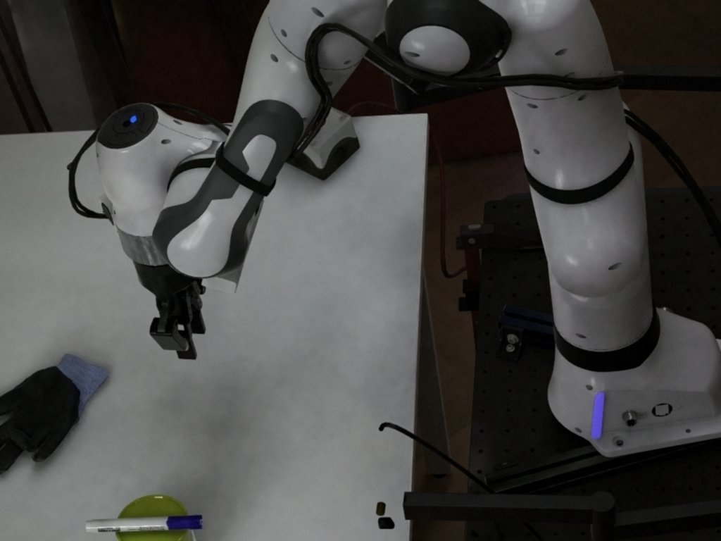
depth at the surface at <498, 56> - 2.52 m
dist the whiteboard marker near <123, 527> to the surface at <85, 100> - 1.45 m
measured depth of the whiteboard marker near <123, 527> - 2.85 m
